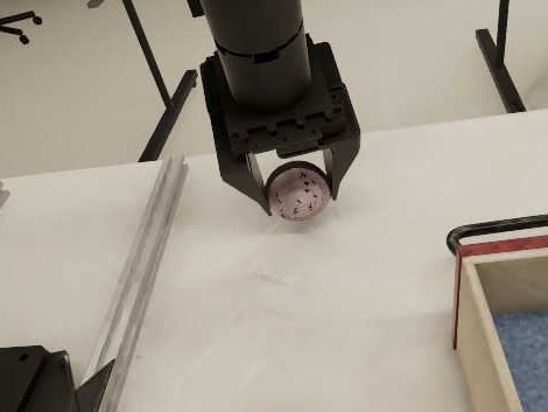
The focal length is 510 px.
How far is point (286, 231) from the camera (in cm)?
44.4
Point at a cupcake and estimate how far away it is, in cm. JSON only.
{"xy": [295, 198], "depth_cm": 39.7}
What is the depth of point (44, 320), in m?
0.41
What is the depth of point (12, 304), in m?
0.44
